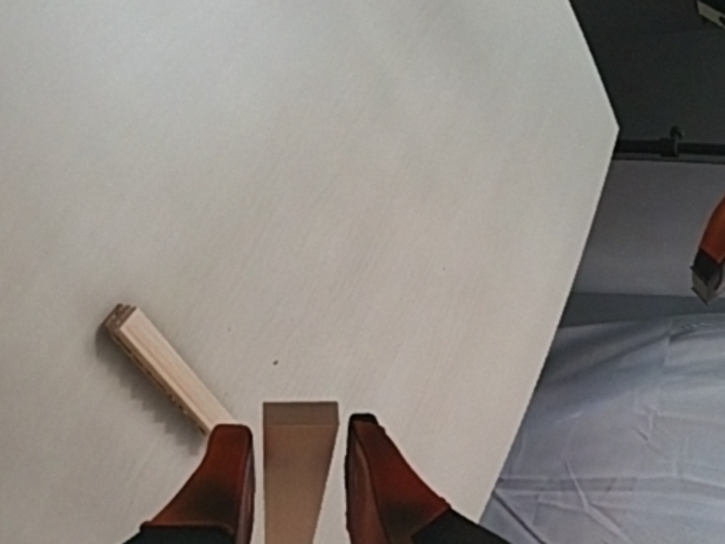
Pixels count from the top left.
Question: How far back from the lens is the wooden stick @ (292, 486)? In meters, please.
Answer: 0.17m.

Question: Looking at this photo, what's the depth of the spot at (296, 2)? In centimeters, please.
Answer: 47cm.

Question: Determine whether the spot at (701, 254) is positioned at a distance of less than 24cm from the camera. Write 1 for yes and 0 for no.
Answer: 1

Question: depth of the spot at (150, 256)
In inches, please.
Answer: 15in.

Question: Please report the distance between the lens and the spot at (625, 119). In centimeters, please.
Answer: 124cm.

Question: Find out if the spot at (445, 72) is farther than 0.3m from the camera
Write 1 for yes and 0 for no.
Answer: 1

